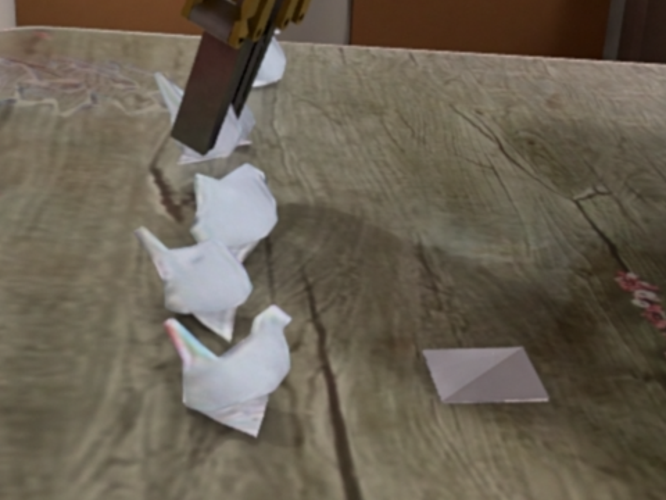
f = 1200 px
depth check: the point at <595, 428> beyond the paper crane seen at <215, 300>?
nope
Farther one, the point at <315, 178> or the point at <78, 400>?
the point at <315, 178>
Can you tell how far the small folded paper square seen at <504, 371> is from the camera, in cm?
about 48.9 centimeters
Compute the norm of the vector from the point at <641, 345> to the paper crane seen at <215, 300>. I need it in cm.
about 18.8 centimeters
